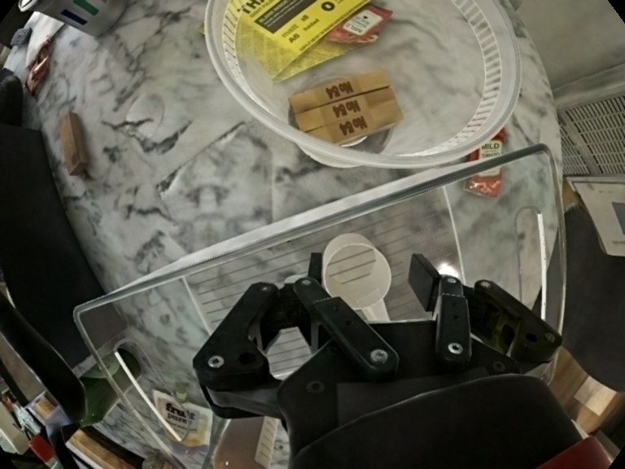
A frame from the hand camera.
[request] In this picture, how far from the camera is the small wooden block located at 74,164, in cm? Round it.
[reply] 19
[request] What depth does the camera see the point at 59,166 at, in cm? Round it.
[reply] 21
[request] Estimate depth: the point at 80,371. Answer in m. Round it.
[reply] 0.25
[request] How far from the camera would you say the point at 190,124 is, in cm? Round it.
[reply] 20
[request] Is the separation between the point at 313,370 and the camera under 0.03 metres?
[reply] no
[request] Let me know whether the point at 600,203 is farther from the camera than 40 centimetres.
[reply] yes
